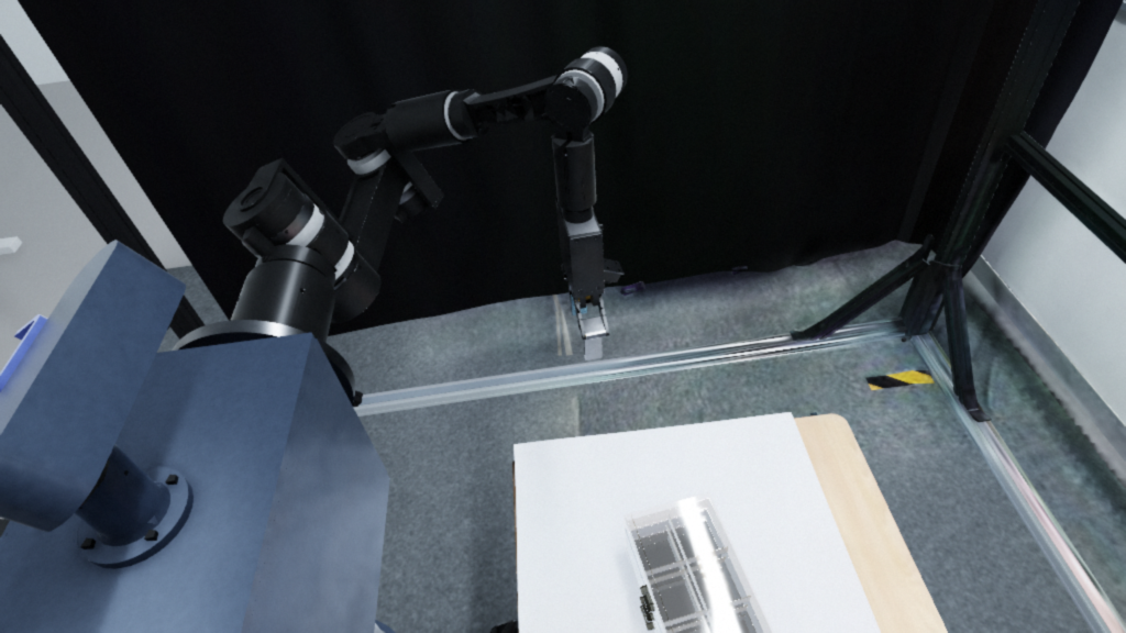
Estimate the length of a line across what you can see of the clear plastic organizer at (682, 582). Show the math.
Physical size ≈ 14.3 cm
Opposite edges: (638, 589), (741, 561)
Size in pixels = √((741 − 638)² + (589 − 561)²) = 107 px
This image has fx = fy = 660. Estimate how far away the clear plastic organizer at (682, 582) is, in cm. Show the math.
Depth = focal length × physical size ÷ size in pixels = 660 × 14.3 ÷ 107 = 88.2 cm
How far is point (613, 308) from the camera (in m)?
2.259
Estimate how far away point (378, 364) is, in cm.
218.2
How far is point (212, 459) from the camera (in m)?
0.455
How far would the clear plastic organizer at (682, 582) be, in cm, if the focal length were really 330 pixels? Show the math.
Depth = focal length × physical size ÷ size in pixels = 330 × 14.3 ÷ 107 = 44.1 cm
